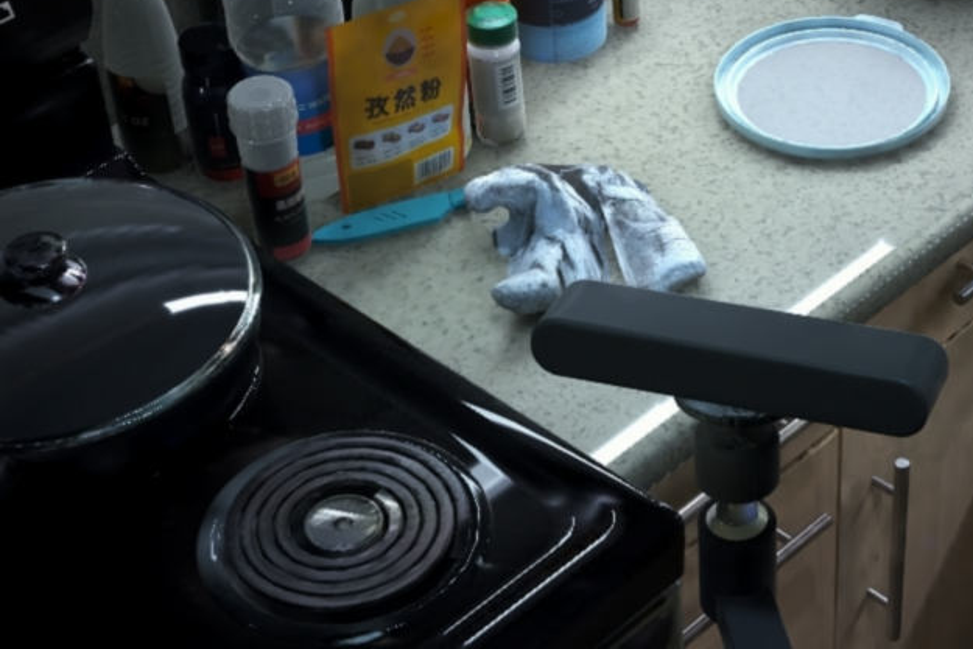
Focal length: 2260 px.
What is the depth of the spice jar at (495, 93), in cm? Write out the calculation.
Real size ≈ 3.9 cm
Opposite edges: (473, 95), (522, 91)
Size in the image = sqrt((522 - 473)^2 + (95 - 91)^2) = 49 px
Depth = focal length * real size / size in the image = 2260 * 3.9 / 49 = 179.9 cm
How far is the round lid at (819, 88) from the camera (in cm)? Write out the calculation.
Real size ≈ 18.8 cm
Opposite edges: (716, 95), (949, 81)
Size in the image = sqrt((949 - 716)^2 + (95 - 81)^2) = 233 px
Depth = focal length * real size / size in the image = 2260 * 18.8 / 233 = 182.4 cm
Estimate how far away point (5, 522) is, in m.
1.416
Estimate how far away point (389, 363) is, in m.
1.501
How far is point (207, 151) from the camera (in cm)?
174.8
